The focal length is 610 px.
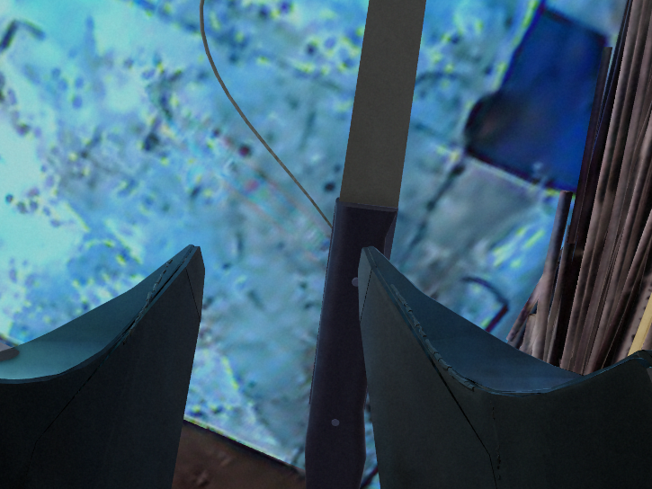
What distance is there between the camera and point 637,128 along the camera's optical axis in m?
0.188

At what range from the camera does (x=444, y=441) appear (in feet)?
0.259

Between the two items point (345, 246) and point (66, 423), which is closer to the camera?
point (66, 423)

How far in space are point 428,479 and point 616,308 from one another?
14.4cm

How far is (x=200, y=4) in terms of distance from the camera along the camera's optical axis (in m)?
0.182

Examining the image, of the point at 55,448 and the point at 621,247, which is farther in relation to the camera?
the point at 621,247

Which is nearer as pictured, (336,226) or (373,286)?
(373,286)

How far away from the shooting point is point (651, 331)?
208 millimetres

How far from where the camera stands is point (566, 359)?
215mm

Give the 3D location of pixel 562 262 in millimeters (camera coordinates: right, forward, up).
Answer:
(78, 210, -6)

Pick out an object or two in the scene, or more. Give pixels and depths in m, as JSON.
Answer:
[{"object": "thin curved rod", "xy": [201, 1], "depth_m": 0.182}]

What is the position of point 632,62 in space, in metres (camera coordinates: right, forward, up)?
(0.090, 0.187, 0.054)

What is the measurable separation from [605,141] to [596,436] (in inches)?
6.84

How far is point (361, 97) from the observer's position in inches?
7.33

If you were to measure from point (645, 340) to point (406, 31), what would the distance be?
4.98 inches

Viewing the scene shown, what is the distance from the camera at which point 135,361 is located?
95 mm

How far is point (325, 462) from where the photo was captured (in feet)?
0.747

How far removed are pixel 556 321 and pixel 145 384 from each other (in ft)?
0.530
